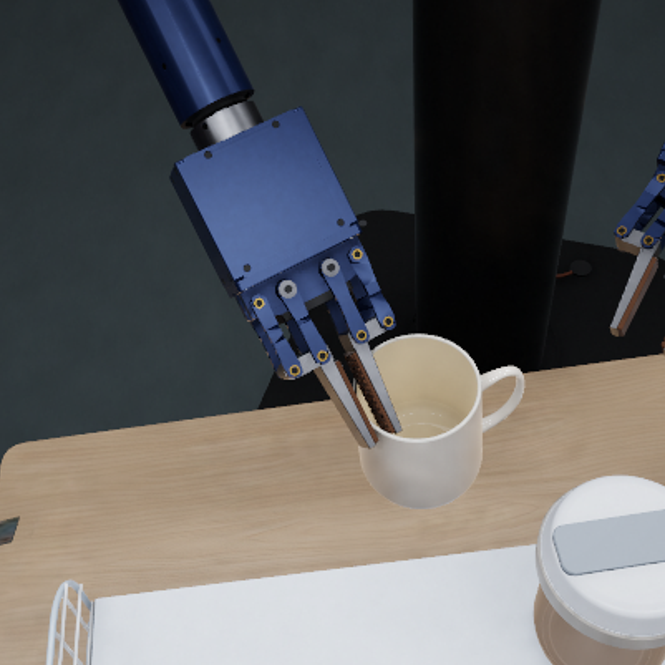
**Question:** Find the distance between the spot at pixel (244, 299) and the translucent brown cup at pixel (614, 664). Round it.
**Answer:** 27 centimeters

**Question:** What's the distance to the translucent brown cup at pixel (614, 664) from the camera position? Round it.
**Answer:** 46 centimeters

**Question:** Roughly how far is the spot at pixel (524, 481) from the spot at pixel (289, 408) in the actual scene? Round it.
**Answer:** 22 centimeters

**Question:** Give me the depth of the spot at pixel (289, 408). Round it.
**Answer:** 88 centimeters

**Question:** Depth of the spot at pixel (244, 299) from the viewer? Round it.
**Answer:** 54 centimeters

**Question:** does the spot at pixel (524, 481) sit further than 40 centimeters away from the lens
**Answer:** yep

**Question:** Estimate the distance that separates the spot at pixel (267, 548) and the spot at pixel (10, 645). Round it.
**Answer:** 22 centimeters

